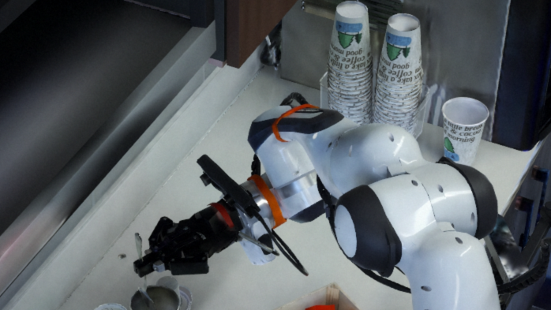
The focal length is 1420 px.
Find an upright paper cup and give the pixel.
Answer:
(465, 136)

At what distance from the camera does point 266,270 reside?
8.192 feet

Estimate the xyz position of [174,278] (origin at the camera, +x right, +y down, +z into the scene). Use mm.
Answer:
(-170, 209, 2394)

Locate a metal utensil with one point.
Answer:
[152,308]

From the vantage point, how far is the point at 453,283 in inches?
68.31

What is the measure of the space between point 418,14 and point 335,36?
0.165 m

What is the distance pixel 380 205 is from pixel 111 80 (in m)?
0.375

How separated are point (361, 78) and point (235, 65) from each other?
2.671 ft

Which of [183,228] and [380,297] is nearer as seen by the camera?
[183,228]

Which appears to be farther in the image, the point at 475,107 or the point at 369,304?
the point at 475,107

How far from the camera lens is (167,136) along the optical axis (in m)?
2.633

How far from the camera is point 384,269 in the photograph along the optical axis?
1.798m

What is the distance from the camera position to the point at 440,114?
9.209 ft

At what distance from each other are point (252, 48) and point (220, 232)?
373 mm

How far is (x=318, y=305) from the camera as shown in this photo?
7.727 feet

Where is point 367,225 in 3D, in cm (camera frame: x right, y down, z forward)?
(11.5, 8.9, 177.7)

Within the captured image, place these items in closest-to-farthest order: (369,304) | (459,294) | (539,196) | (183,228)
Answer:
(459,294) → (183,228) → (369,304) → (539,196)

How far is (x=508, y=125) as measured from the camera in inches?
108.12

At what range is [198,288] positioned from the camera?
2460 mm
